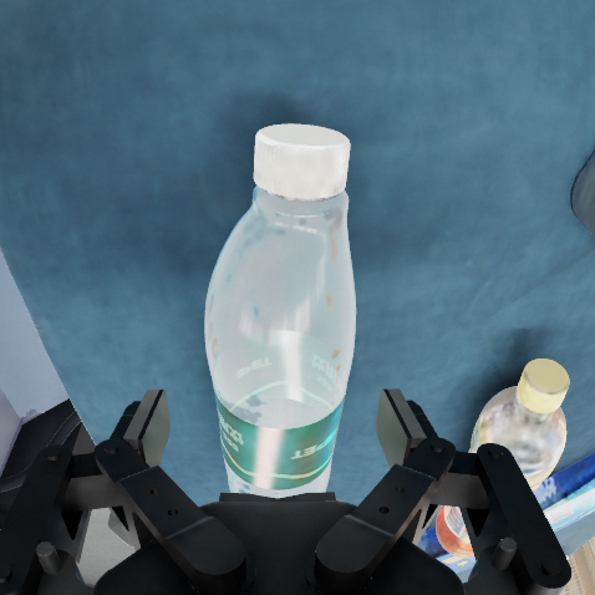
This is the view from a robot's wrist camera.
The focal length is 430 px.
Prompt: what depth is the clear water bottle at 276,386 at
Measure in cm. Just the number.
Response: 15.5

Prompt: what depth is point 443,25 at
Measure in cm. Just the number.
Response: 13.6

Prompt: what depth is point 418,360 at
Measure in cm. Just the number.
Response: 24.1

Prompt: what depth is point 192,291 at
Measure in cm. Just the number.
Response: 20.4

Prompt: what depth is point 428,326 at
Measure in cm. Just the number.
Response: 22.6

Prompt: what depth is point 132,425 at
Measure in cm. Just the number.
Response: 13.2

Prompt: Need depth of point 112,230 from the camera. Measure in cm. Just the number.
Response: 18.1

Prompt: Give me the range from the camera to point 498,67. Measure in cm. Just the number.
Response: 14.5

